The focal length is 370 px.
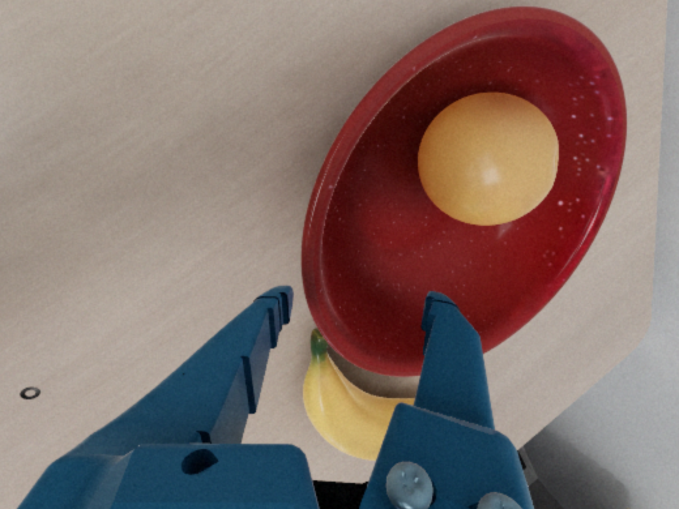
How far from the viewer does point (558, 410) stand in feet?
1.445

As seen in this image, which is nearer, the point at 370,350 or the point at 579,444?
the point at 370,350

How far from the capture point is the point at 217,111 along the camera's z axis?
0.463 feet

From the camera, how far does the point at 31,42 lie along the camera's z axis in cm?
11.0

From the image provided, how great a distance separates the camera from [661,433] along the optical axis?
69.4 centimetres

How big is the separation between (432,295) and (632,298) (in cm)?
38.1

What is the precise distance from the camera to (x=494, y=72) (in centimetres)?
16.2

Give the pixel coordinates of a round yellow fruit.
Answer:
(468, 176)

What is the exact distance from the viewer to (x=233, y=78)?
5.40 inches

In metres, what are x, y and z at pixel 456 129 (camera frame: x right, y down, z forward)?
(0.047, -0.052, 0.146)

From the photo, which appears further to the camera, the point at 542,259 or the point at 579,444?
the point at 579,444

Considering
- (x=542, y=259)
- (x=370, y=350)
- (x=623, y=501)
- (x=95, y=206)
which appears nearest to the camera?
(x=95, y=206)

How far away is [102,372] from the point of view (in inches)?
7.12

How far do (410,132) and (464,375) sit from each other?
5.11 inches

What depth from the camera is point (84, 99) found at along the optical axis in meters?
0.123

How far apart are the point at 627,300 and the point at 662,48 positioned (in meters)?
0.249

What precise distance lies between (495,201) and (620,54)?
0.161 m

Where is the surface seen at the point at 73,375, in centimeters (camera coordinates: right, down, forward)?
(-12.0, 5.3, 17.6)
